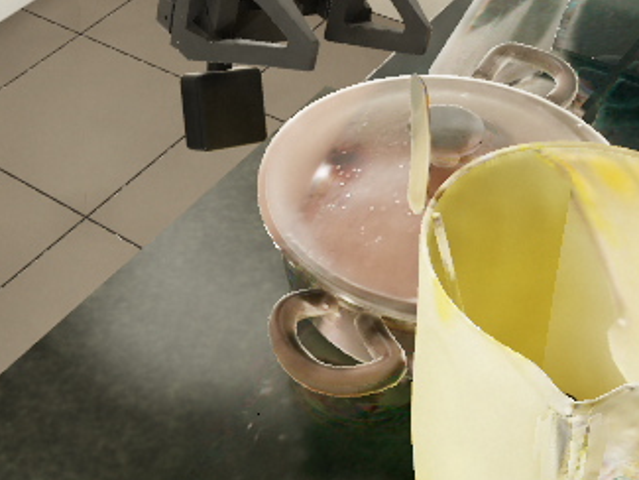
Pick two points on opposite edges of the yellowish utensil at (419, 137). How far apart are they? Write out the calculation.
Physical span ≈ 5.8 cm
Endpoints: (418, 213), (420, 76)
Span in the image = √((420 − 418)² + (213 − 76)²) = 137 px
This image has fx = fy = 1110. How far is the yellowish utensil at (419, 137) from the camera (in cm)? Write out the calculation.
Distance = focal length × physical span ÷ span in the image = 1110 × 5.8 ÷ 137 = 47.0 cm
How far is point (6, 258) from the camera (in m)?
2.067
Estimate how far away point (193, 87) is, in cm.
59.3
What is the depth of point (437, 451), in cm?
48.7
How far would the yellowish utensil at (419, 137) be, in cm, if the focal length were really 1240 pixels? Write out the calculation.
Distance = focal length × physical span ÷ span in the image = 1240 × 5.8 ÷ 137 = 52.5 cm
